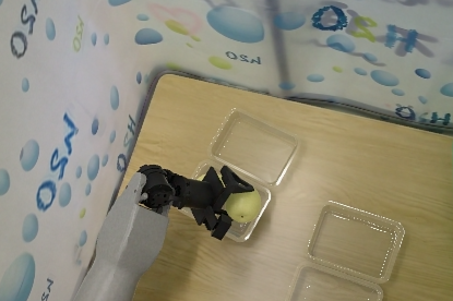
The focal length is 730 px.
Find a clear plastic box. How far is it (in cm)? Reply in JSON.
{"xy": [337, 239], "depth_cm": 155.4}
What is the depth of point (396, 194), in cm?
156.1
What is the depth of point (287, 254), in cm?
156.9
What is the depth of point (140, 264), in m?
1.360
